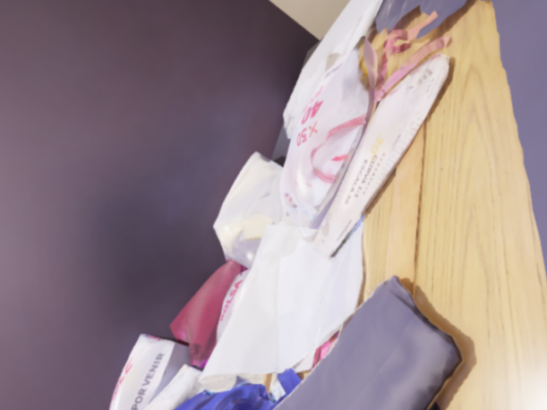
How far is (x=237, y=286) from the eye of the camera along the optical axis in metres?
0.673

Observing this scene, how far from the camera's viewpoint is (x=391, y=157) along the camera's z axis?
1.374ft

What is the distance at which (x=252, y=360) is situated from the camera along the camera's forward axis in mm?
462

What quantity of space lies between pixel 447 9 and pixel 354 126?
22.5 cm

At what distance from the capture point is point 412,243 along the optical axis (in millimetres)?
300

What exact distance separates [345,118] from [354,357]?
1.510 ft

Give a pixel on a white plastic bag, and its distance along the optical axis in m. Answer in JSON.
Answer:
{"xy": [347, 85], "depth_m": 0.608}

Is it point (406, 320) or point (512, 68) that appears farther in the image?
point (512, 68)

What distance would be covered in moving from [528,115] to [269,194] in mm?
580

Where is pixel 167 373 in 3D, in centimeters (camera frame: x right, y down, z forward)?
(-19.5, 34.0, 58.4)

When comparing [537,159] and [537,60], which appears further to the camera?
[537,60]

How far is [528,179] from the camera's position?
0.200 m

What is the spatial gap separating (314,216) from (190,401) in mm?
388

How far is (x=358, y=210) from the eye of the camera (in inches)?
17.43

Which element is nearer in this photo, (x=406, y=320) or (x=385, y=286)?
(x=406, y=320)

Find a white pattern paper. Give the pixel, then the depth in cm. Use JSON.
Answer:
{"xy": [310, 280], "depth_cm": 49.5}

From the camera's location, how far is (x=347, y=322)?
1.057 ft

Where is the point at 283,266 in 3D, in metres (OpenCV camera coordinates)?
(0.031, 0.133, 0.588)

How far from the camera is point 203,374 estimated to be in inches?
19.51
